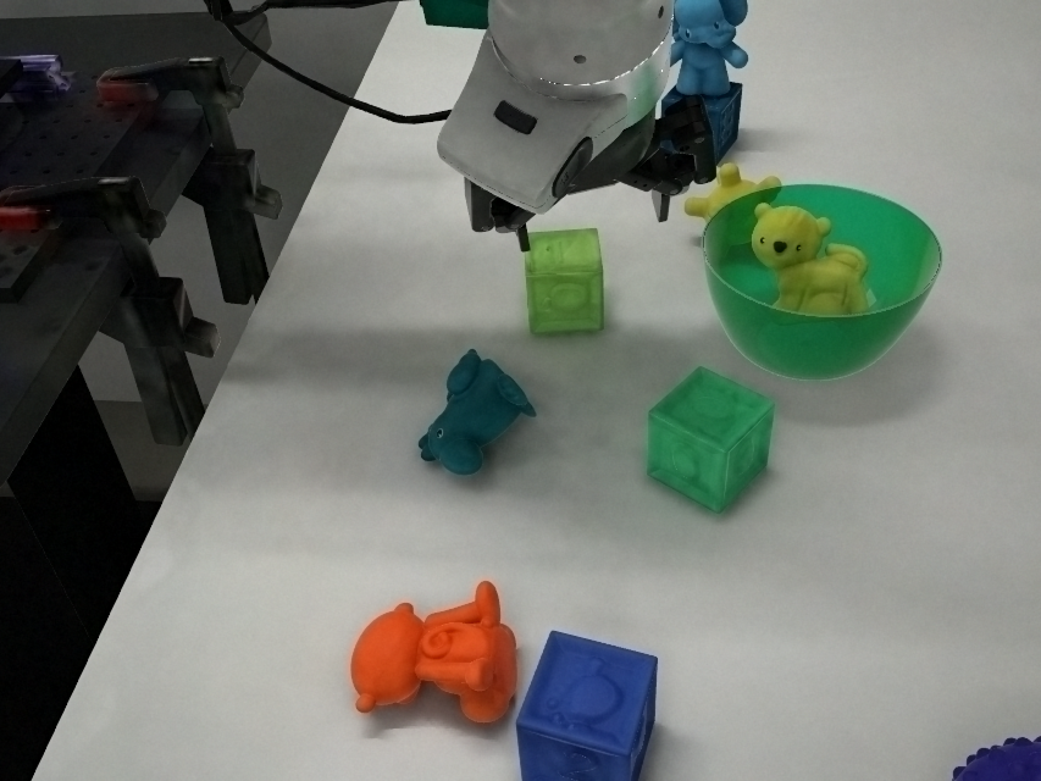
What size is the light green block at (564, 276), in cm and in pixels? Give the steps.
Actual size ≈ 7.3 cm
Edge pixels: (561, 230), (568, 331)
Size in pixels = √((568 - 561)² + (331 - 230)²) = 101 px
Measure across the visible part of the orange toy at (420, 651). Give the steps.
Actual size ≈ 8.3 cm
Edge pixels: (352, 651), (515, 651)
Size in pixels = 515 - 352 = 163 px
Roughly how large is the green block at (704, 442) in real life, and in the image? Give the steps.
Actual size ≈ 7.4 cm
Edge pixels: (678, 491), (738, 383)
Size in pixels = √((738 - 678)² + (491 - 383)²) = 124 px
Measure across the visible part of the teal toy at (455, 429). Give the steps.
Actual size ≈ 7.9 cm
Edge pixels: (424, 461), (510, 375)
Size in pixels = √((510 - 424)² + (461 - 375)²) = 122 px
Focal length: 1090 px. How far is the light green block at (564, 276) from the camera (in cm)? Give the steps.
Depth = focal length × actual size / size in pixels = 1090 × 7.3 / 101 = 78.8 cm
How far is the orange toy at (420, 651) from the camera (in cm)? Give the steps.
Depth = focal length × actual size / size in pixels = 1090 × 8.3 / 163 = 55.5 cm
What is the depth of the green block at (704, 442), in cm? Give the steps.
Depth = focal length × actual size / size in pixels = 1090 × 7.4 / 124 = 65.0 cm
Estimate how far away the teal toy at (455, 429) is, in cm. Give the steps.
Depth = focal length × actual size / size in pixels = 1090 × 7.9 / 122 = 70.6 cm
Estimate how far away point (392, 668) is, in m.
0.541
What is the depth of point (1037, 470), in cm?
65.5
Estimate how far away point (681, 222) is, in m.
0.882
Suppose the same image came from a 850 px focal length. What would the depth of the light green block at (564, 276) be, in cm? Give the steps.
Depth = focal length × actual size / size in pixels = 850 × 7.3 / 101 = 61.4 cm
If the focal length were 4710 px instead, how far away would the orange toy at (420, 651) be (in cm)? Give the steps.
Depth = focal length × actual size / size in pixels = 4710 × 8.3 / 163 = 239.8 cm
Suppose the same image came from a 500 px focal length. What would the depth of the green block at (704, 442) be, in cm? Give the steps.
Depth = focal length × actual size / size in pixels = 500 × 7.4 / 124 = 29.8 cm
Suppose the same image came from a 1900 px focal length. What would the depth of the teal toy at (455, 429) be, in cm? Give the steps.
Depth = focal length × actual size / size in pixels = 1900 × 7.9 / 122 = 123.0 cm
